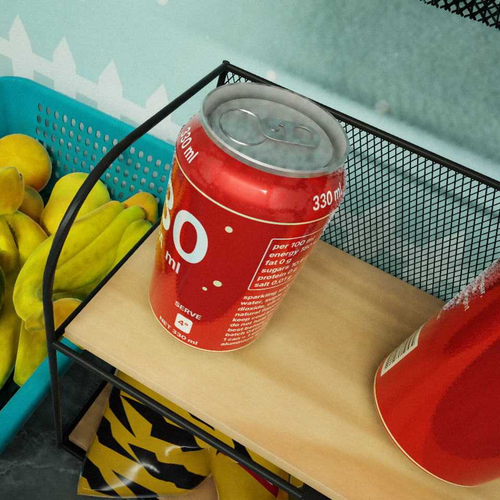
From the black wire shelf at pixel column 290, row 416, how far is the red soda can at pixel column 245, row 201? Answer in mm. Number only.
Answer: 119
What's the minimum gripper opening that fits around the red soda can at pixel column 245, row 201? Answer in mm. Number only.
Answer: 62
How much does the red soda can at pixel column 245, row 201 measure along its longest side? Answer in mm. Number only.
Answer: 120
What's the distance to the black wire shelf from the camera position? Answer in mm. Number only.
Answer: 203
